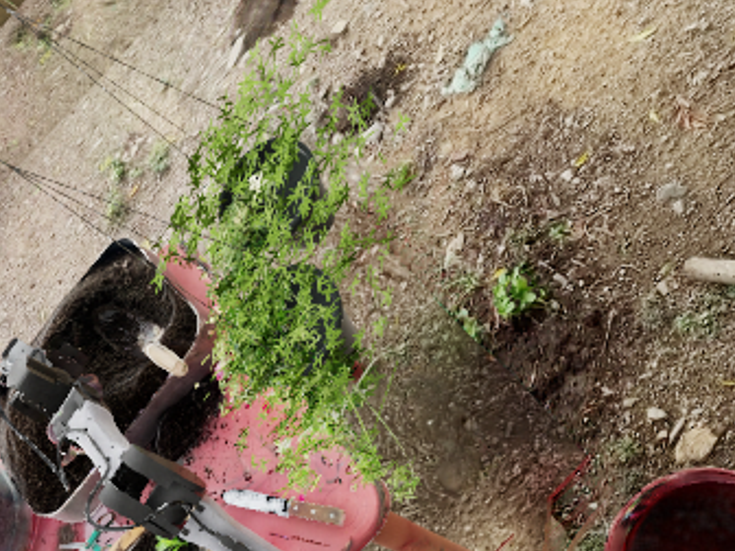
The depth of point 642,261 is 2.50 m.
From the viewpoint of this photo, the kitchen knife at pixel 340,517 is 1.80 m away.
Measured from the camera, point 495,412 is 2.57 m away.
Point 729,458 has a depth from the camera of 2.25 m.
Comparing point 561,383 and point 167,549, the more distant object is point 561,383.
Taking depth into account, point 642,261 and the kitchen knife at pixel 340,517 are 1.02 m apart.
